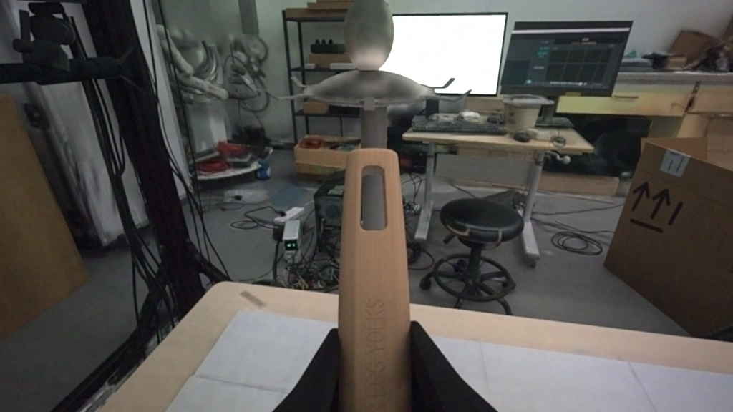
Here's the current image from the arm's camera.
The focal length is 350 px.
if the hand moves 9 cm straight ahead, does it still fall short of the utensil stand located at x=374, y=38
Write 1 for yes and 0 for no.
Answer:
1
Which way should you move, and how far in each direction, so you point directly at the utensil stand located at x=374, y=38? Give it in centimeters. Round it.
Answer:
0 right, 9 up
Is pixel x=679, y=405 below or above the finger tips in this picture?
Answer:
below
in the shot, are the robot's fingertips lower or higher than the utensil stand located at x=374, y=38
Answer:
lower
